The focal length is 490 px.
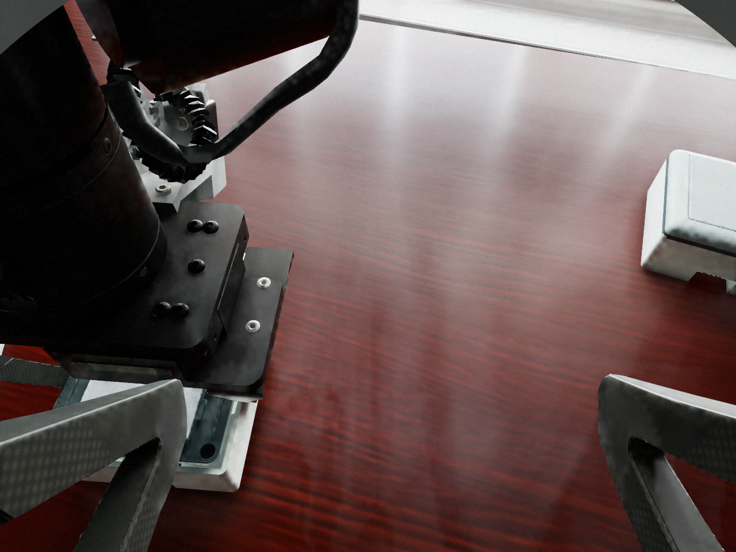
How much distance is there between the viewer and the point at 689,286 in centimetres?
33.3

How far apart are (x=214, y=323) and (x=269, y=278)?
4.3 centimetres

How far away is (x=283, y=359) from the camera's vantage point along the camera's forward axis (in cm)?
29.5

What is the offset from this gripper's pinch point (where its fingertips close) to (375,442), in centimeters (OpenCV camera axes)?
(-0.1, 6.2, 15.5)

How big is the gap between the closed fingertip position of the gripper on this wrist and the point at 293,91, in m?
0.091

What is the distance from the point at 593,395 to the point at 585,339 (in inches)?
1.48

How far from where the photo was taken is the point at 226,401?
0.232 m

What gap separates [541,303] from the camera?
323mm

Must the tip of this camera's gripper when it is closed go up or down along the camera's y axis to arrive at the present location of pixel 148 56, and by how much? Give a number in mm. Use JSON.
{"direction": "up", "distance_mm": 86}

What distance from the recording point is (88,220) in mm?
134

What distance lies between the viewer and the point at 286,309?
0.317m

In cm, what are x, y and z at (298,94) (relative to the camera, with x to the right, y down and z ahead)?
(-2.0, -5.3, 14.1)

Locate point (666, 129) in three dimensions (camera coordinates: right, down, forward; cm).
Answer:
(26.8, -13.1, 43.9)

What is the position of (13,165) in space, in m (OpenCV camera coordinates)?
(-0.082, -0.025, 0.113)

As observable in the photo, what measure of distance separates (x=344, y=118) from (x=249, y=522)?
1.096ft

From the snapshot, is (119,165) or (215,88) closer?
(119,165)

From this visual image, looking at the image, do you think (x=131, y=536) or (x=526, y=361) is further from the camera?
(x=526, y=361)

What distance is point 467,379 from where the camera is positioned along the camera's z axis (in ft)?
0.949

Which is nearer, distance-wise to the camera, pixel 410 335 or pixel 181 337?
pixel 181 337

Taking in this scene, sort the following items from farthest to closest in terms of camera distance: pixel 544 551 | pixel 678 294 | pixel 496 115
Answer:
pixel 496 115
pixel 678 294
pixel 544 551

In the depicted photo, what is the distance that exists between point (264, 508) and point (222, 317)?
126 mm

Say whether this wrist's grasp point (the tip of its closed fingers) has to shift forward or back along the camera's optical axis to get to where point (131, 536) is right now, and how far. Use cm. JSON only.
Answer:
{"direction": "back", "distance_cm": 2.4}

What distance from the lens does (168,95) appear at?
0.206m

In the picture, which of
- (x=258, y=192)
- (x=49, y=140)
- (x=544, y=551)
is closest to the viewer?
(x=49, y=140)

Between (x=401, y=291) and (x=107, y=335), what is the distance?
0.663ft

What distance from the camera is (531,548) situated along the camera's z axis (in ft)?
0.774

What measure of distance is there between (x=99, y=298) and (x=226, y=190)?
244 mm
